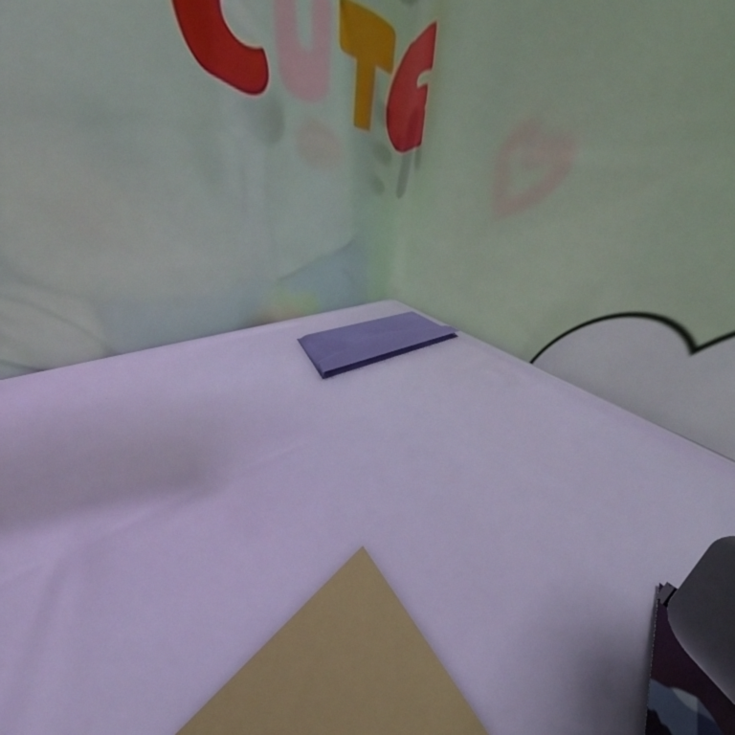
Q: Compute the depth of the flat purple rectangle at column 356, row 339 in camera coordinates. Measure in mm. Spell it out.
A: Three hundred seventeen millimetres.
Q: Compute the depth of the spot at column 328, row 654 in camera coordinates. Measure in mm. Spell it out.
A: Ninety-nine millimetres.
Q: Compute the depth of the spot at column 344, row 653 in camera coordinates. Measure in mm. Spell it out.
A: Ninety-nine millimetres.
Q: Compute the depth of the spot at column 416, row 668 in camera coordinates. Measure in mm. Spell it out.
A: Ninety-six millimetres.
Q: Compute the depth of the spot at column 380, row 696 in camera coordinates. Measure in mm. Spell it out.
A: Ninety-one millimetres.
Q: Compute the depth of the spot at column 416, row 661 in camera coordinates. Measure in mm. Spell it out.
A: Ninety-eight millimetres.
